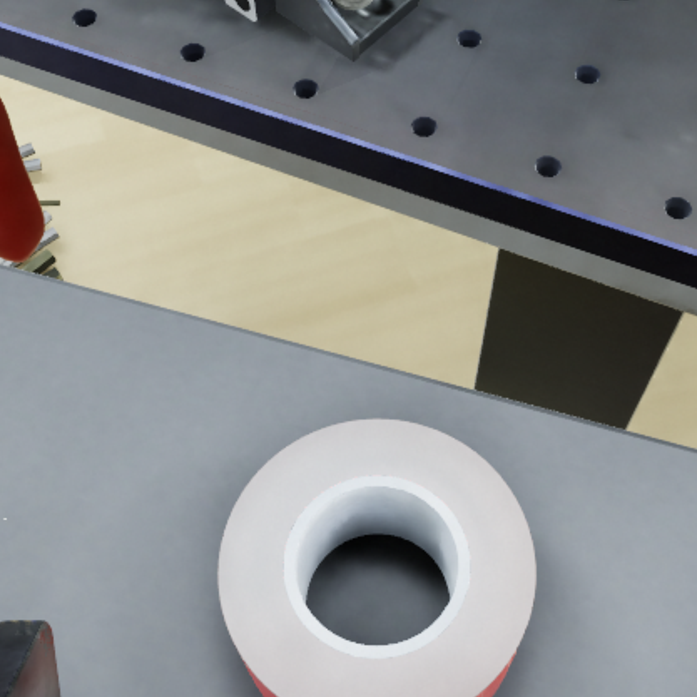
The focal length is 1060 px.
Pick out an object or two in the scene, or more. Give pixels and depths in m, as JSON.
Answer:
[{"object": "red tape roll", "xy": [465, 651], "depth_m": 0.166}]

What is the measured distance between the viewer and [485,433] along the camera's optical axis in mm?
210

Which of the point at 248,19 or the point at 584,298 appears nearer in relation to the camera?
the point at 248,19

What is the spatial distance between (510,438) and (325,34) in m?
0.110

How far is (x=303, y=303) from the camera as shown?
108.0cm

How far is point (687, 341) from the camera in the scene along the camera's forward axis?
3.427 ft

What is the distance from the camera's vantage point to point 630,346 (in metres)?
0.455

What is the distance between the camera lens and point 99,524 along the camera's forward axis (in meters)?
0.204

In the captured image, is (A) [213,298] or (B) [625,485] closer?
(B) [625,485]

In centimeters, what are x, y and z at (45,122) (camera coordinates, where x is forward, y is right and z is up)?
(120.4, -34.0, 25.4)

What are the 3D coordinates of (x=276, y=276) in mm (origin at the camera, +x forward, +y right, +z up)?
(1096, -74, 74)

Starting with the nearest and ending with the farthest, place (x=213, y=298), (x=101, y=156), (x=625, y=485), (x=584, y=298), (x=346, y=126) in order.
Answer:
(x=625, y=485), (x=346, y=126), (x=584, y=298), (x=213, y=298), (x=101, y=156)

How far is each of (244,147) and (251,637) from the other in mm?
152

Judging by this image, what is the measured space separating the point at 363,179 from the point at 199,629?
12.6 cm

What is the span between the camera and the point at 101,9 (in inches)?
10.41

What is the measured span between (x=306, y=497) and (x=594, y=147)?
11.3 centimetres

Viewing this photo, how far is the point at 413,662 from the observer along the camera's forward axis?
16.5 cm

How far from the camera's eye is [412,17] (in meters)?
0.261
